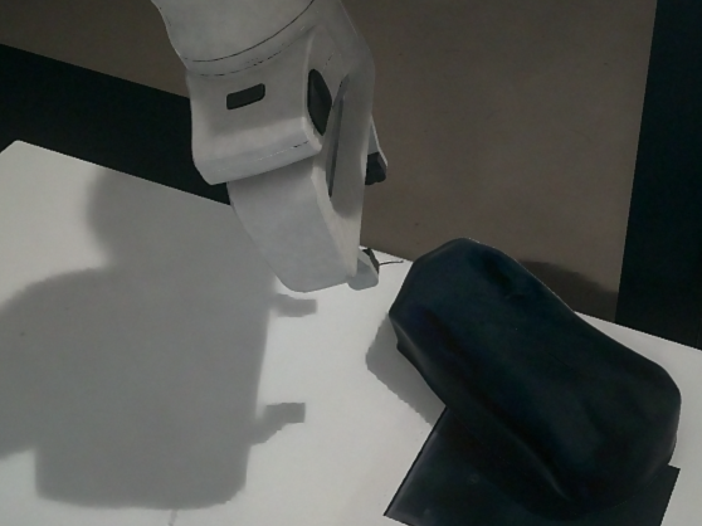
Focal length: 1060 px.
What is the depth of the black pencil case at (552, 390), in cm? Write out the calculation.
Real size ≈ 19.5 cm
Edges: (405, 276), (659, 473)
Apparent size = √((659 − 405)² + (473 − 276)²) = 321 px
Depth = focal length × real size ÷ apparent size = 1060 × 19.5 ÷ 321 = 64.4 cm
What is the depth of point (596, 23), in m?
2.44
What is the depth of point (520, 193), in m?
2.01
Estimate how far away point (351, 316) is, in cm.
74.4
